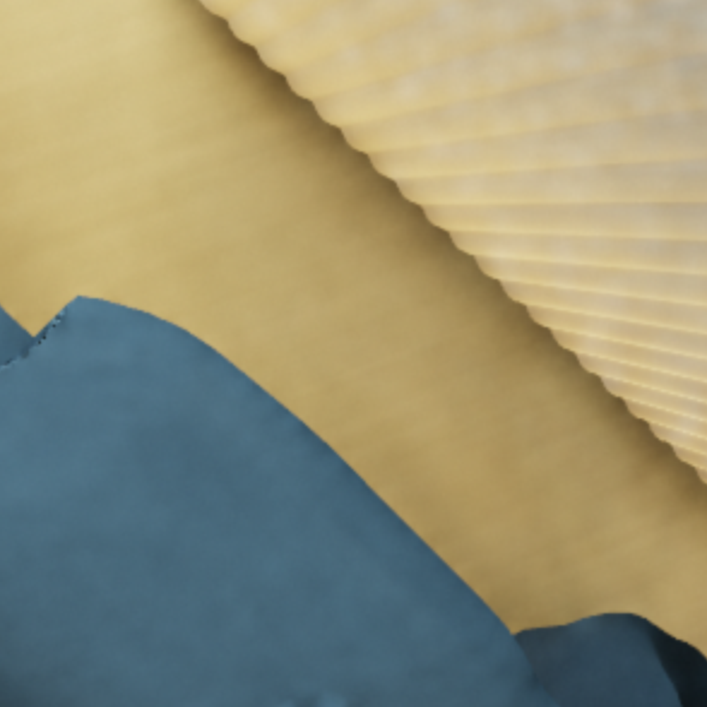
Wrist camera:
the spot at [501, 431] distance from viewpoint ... 0.274 meters
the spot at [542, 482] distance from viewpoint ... 0.277 meters
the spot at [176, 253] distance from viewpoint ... 0.255 meters
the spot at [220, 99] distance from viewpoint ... 0.255 meters
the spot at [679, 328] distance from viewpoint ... 0.214 meters
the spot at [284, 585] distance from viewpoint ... 0.123 meters
